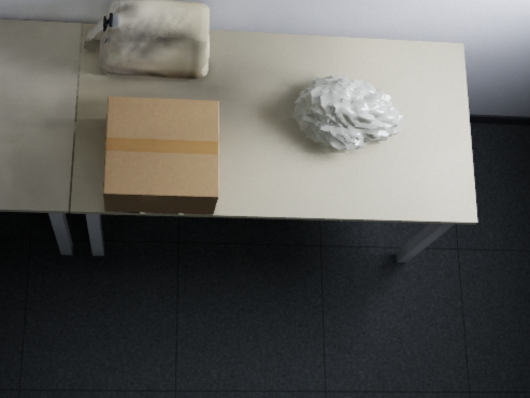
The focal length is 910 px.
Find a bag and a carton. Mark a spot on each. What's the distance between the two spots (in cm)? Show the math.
Bag: at (171, 46), depth: about 300.0 cm
Carton: at (168, 169), depth: about 288.0 cm
Gap in the image plane: about 40.3 cm
Depth gap = 300.0 - 288.0 = 12.0 cm
Total distance = sqrt(gap in the image plane^2 + depth gap^2) = sqrt(40.3^2 + 12.0^2) = 42.0 cm
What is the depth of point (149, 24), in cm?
297.2
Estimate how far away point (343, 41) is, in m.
3.33
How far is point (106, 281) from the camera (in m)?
3.69
